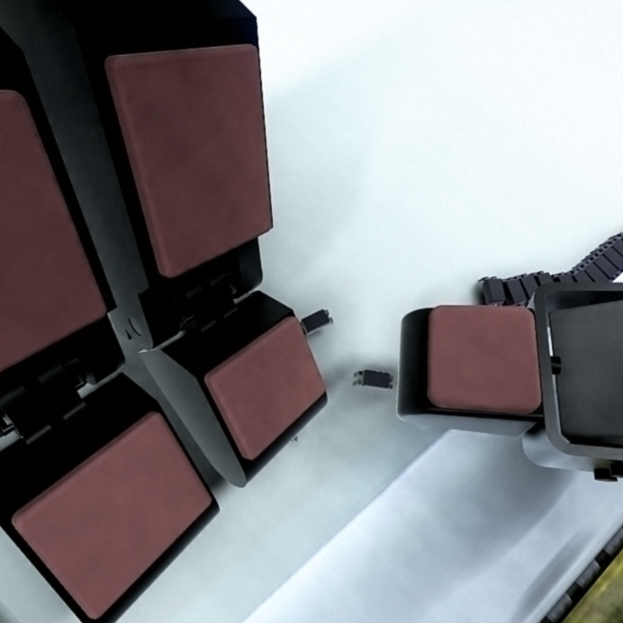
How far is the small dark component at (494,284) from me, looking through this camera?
13 centimeters, roughly.

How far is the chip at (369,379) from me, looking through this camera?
12 centimeters, roughly.

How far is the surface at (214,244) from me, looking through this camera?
7 centimeters, roughly.

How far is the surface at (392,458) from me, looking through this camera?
12 centimeters, roughly.

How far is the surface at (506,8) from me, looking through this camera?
18 centimeters, roughly.

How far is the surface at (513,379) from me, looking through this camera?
8 centimeters, roughly.

